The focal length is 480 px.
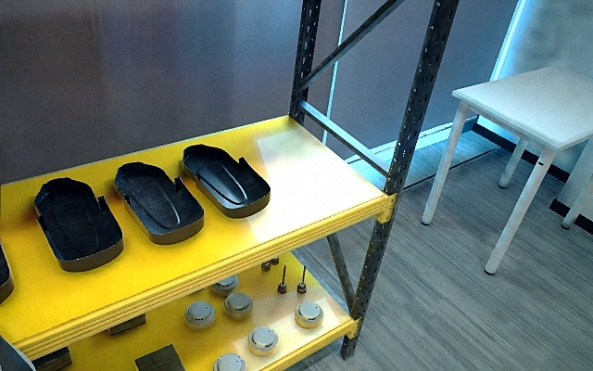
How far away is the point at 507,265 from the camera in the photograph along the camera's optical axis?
2.27m

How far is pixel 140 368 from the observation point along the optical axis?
4.410 feet

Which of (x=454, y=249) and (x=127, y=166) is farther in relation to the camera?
(x=454, y=249)

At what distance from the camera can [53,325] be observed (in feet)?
2.87

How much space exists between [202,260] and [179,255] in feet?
0.17

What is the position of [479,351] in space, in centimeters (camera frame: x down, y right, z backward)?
(63.7, 70.4, -185.9)

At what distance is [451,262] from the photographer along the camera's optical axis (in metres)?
2.24

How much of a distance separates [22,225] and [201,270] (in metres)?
0.42

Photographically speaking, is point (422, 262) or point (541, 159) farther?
point (422, 262)

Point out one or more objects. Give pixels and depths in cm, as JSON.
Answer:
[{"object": "black plastic shell", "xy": [85, 247], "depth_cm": 102.9}, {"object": "white table", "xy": [544, 111], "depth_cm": 194.4}]

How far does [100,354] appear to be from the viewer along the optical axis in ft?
4.69

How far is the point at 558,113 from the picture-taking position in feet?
6.38

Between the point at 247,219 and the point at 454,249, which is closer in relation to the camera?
the point at 247,219

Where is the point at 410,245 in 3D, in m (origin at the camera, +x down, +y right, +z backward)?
(0.286, 0.543, -2.310)

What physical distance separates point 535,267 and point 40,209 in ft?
6.89

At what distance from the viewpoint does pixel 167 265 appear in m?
1.02

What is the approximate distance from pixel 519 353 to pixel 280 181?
1.25 metres

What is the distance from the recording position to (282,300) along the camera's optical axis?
1667 millimetres
